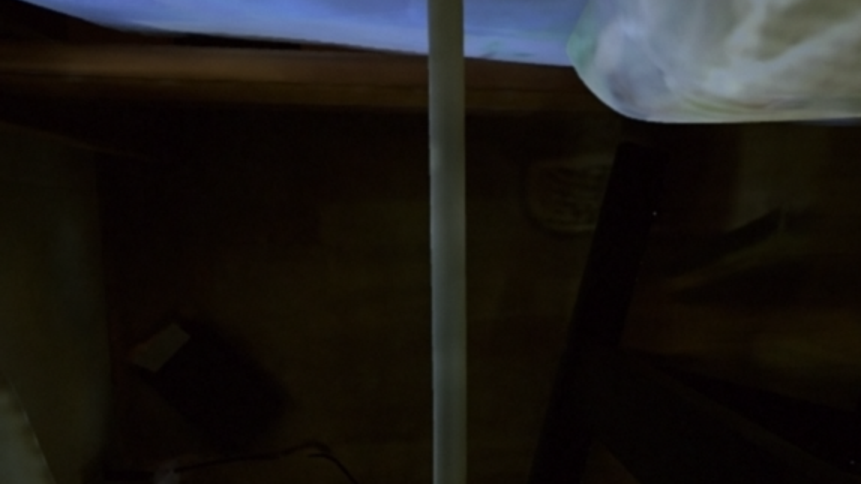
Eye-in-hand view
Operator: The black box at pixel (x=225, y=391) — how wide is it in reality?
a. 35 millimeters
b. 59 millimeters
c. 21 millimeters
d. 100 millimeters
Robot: d
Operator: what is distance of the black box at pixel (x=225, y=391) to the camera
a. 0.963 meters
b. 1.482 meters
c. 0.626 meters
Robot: a
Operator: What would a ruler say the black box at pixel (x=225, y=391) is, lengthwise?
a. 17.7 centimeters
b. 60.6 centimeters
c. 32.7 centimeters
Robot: a
